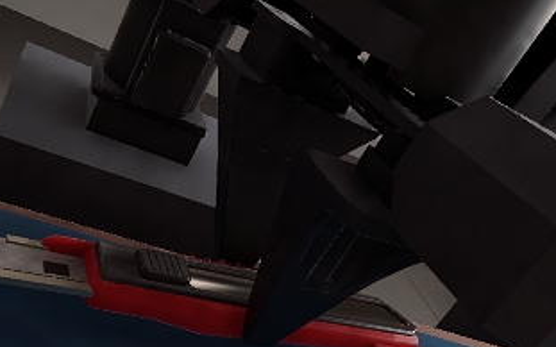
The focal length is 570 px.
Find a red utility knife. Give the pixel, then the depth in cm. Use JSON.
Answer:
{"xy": [140, 270], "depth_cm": 15.8}

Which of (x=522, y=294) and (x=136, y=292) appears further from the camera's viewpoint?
(x=136, y=292)

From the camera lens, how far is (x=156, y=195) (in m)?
0.279

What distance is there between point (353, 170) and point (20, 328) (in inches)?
4.06

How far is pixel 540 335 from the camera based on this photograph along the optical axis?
8.2 centimetres

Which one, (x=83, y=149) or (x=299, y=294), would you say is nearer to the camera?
(x=299, y=294)

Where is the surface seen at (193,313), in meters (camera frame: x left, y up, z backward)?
(0.025, -0.042, -0.165)

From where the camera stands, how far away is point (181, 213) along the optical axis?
0.944 ft

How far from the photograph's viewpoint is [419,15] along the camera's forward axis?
0.132 meters

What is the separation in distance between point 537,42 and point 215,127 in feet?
0.899

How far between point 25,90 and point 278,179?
6.99 inches

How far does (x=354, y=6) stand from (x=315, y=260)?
0.063 metres

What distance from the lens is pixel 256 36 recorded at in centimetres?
18.6

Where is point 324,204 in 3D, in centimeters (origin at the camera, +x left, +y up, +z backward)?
(-1.0, -0.7, -12.4)

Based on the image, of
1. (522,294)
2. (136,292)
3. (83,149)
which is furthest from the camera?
(83,149)

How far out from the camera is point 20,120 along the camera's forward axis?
0.266 m

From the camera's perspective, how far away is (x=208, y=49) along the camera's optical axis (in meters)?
0.290

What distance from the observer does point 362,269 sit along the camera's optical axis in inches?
6.26
